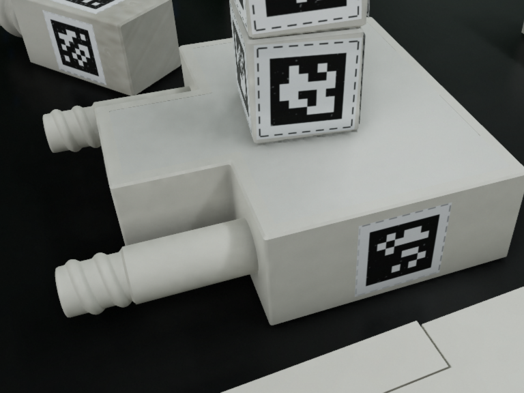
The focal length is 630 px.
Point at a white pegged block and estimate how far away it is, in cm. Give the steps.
Pixel: (195, 163)
Opposite edges: (113, 202), (499, 143)
Span in pixels = √((499 - 113)² + (202 - 143)²) = 390 px
True span ≈ 10.2 cm
Depth = focal length × true span / span in pixels = 630 × 10.2 / 390 = 16.5 cm
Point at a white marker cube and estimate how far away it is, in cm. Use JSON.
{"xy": [298, 93], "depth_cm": 16.2}
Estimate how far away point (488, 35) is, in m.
0.296
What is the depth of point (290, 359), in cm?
15.5
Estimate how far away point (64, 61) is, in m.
0.253
